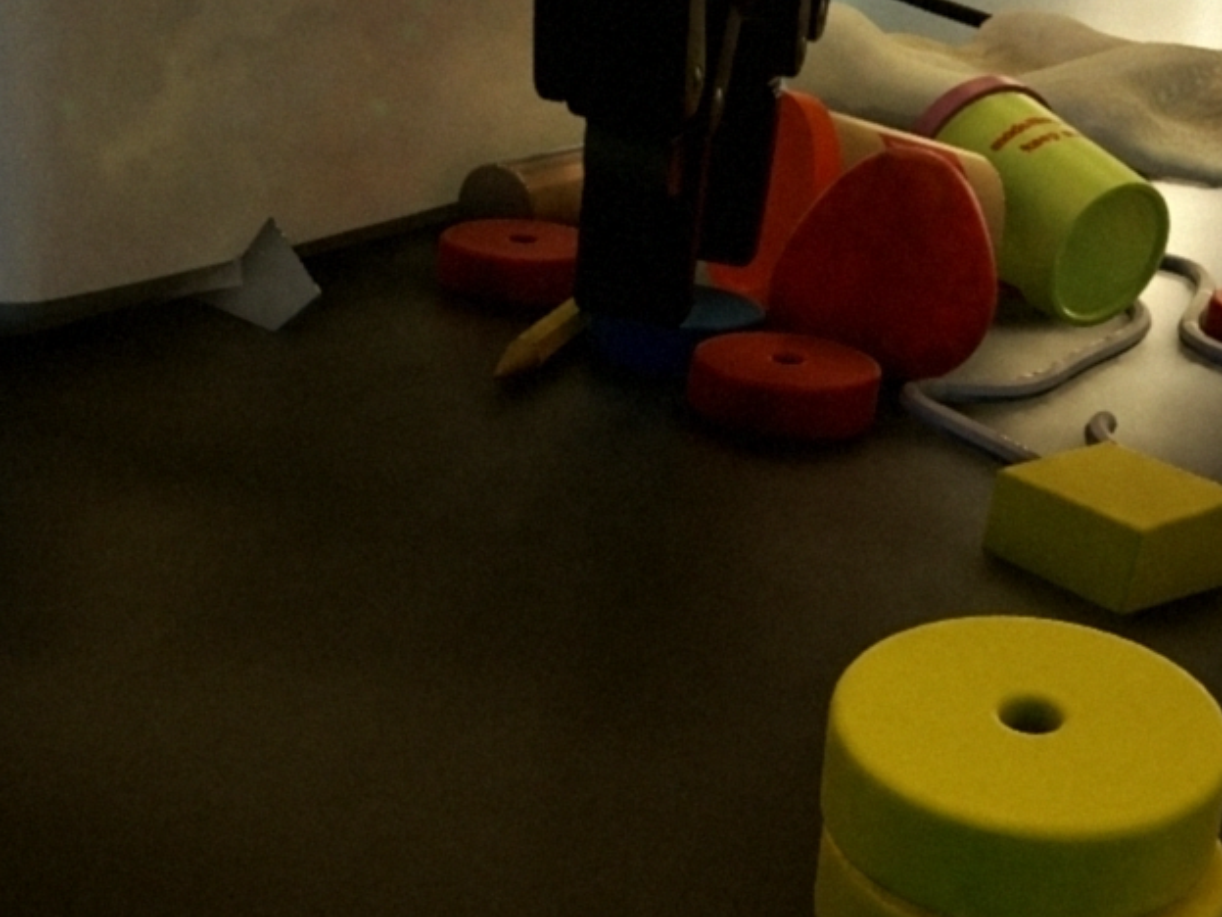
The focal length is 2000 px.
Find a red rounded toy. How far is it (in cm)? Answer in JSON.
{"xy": [839, 273], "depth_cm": 38.7}
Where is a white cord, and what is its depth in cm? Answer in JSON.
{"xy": [1201, 345], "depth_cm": 45.0}
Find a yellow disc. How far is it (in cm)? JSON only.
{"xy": [1058, 794], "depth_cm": 16.2}
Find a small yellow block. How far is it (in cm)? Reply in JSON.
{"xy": [1111, 553], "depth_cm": 30.7}
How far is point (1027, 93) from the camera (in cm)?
48.7
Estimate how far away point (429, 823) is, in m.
0.228
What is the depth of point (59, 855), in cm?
21.3
